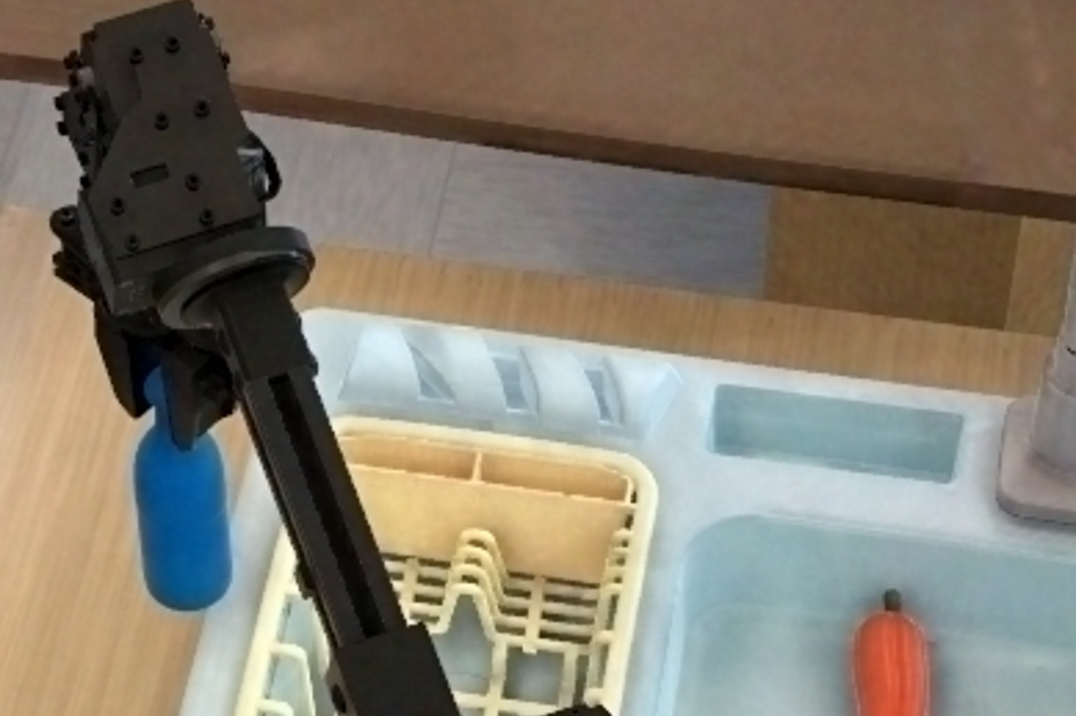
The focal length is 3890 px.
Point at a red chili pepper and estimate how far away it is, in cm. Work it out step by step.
Location: (889, 631)
Opposite edges: (857, 703), (927, 715)
Apparent span = √((927 − 857)² + (715 − 703)²) = 71 px
Real span ≈ 2.5 cm
Distance from the camera = focal length × real span ÷ apparent span = 3890 × 2.5 ÷ 71 = 137.0 cm
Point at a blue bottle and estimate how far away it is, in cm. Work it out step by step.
Location: (181, 521)
Opposite edges: (132, 491), (226, 484)
Apparent span = √((226 − 132)² + (491 − 484)²) = 94 px
Real span ≈ 3.2 cm
Distance from the camera = focal length × real span ÷ apparent span = 3890 × 3.2 ÷ 94 = 132.4 cm
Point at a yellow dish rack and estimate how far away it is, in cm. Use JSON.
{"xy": [482, 474], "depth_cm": 144.0}
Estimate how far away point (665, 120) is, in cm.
154.6
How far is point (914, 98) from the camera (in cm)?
154.7
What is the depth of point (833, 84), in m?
1.554
